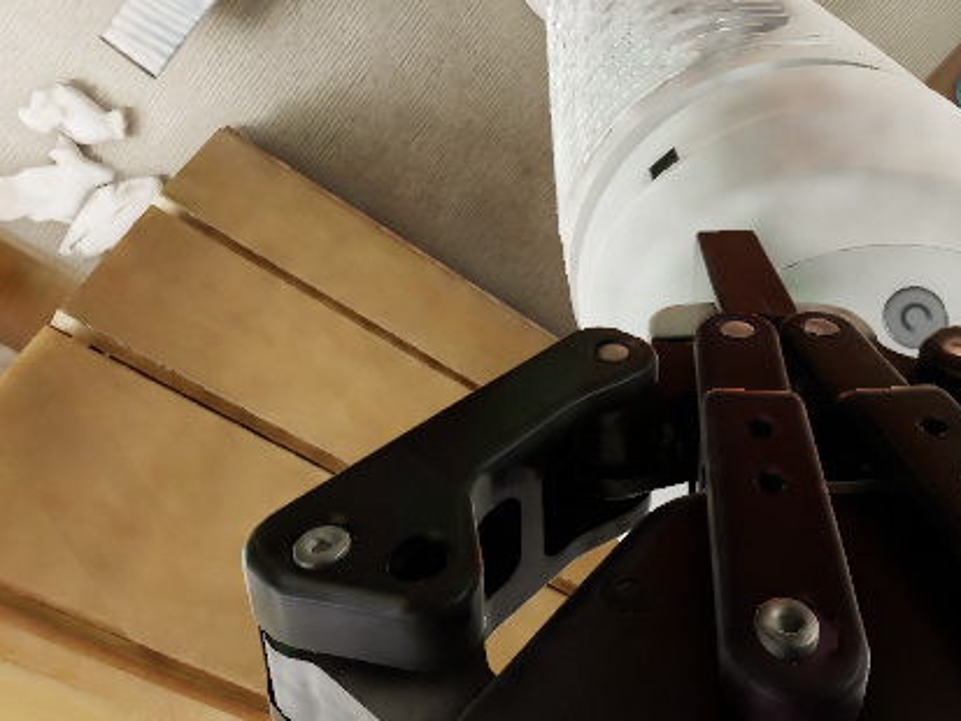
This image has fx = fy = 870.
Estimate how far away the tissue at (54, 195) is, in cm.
104.7
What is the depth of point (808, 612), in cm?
7.0
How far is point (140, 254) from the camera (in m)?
0.77
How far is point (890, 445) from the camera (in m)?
0.09
